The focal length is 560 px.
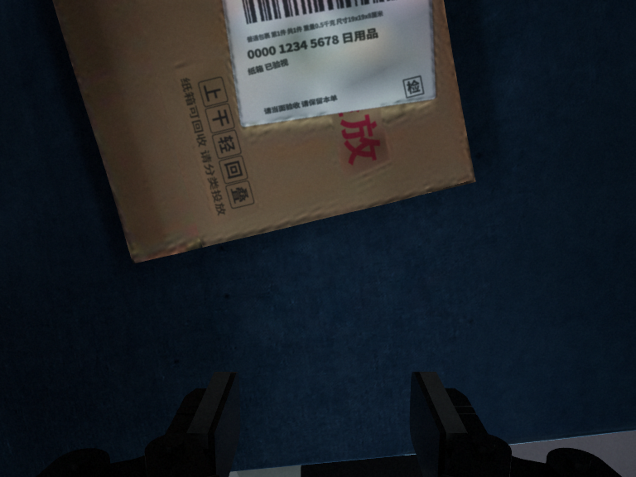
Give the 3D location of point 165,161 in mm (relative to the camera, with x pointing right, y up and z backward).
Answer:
(-78, 39, -285)

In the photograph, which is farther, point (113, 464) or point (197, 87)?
point (197, 87)

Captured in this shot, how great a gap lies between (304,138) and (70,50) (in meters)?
0.122

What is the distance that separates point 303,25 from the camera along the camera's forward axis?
272 mm

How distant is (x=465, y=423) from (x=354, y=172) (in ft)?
0.552

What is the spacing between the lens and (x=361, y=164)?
288 millimetres

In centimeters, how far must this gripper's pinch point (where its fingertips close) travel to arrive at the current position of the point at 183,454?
5.5

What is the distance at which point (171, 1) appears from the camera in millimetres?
270

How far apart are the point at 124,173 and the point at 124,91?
0.041 metres

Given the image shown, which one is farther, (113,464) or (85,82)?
(85,82)

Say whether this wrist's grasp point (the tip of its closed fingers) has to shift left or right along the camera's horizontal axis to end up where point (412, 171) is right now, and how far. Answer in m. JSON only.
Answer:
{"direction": "right", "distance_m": 0.047}

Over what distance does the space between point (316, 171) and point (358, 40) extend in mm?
67

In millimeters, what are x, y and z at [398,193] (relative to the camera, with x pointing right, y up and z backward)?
(42, 24, -292)

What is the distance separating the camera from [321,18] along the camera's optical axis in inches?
10.69

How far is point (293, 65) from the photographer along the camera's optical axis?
0.276m

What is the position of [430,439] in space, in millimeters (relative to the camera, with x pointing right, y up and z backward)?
(28, -51, -141)

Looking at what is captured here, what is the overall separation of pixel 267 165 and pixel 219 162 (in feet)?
0.080

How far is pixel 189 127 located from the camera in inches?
11.09

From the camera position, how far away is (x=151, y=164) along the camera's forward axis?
11.23 inches

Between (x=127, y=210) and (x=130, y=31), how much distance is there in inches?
3.49

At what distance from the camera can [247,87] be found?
0.278 m

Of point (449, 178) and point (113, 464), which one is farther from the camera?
point (449, 178)

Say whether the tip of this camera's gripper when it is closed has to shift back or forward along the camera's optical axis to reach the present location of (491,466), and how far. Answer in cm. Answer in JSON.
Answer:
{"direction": "back", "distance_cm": 5.0}

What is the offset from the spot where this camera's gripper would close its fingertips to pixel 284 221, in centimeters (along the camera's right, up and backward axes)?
(-2.0, 5.9, -12.8)

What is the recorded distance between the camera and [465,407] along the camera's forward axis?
15.1cm
